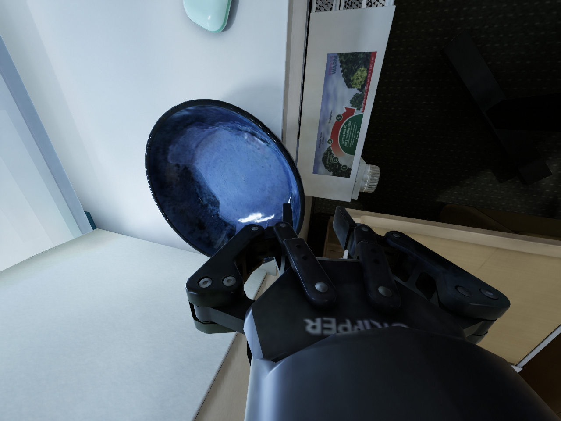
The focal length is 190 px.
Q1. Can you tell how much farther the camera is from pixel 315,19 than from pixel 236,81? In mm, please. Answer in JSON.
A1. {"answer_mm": 84}

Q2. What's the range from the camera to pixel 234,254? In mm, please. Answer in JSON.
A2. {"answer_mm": 95}

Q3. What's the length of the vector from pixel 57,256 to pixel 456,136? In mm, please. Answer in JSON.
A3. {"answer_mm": 1269}

